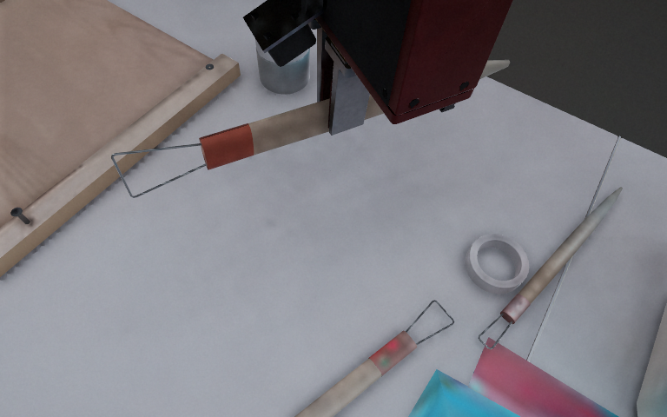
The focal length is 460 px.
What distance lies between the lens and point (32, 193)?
0.374 metres

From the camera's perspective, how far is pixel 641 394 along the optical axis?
309 millimetres

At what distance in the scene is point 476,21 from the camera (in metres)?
0.171

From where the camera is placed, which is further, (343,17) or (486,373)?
(486,373)

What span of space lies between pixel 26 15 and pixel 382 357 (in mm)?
494

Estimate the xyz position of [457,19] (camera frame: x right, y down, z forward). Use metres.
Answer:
(0.044, -0.067, 0.165)

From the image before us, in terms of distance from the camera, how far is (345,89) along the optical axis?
0.273m

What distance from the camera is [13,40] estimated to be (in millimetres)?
463

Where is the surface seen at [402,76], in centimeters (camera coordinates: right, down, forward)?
(2.7, -5.1, 17.9)

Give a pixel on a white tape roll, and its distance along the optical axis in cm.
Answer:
[519, 266], 35.3 cm

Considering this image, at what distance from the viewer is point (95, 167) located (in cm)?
37.1

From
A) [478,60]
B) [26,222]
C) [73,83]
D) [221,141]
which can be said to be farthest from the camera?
[73,83]

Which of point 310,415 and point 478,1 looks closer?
point 478,1

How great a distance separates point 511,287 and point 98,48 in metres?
0.442

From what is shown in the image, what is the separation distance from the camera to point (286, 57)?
23.5cm

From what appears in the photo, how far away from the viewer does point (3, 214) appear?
36.3 cm

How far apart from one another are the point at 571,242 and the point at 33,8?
571 mm

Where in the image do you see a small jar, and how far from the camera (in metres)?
(298, 76), 0.433 metres

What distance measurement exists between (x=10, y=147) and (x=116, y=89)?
10.1 centimetres
